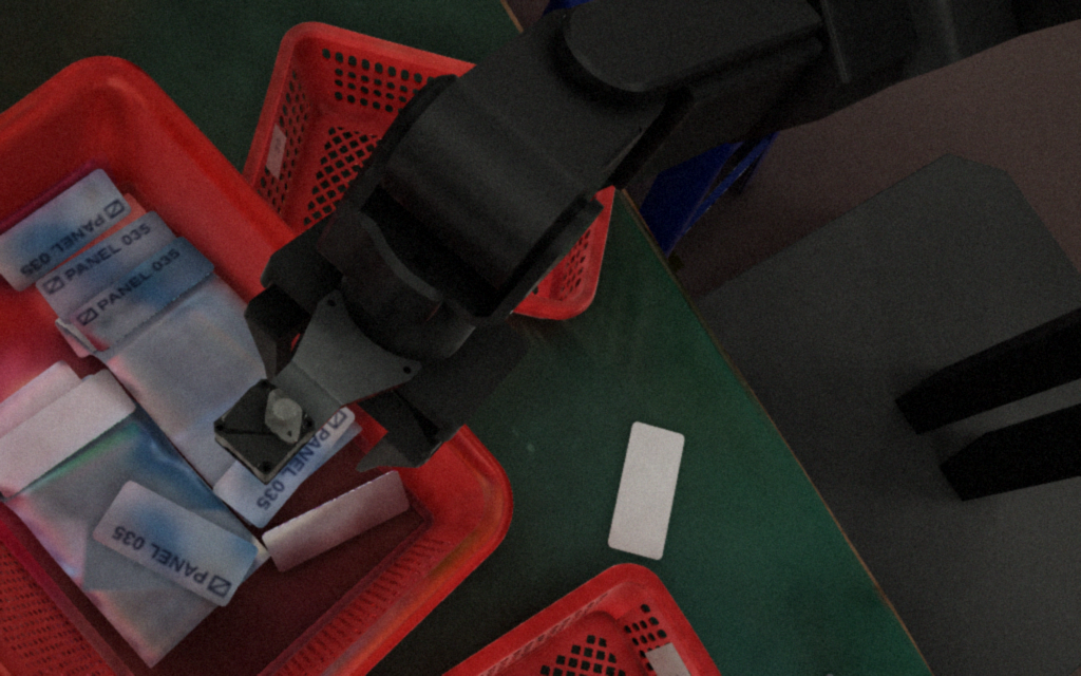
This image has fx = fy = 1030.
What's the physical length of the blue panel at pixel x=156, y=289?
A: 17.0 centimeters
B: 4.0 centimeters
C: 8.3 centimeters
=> C: 8.3 centimeters
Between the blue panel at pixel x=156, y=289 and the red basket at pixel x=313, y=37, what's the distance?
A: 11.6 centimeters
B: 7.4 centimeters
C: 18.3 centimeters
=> C: 18.3 centimeters
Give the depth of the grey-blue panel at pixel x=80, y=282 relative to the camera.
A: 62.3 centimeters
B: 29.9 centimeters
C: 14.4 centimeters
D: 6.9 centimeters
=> A: 62.3 centimeters
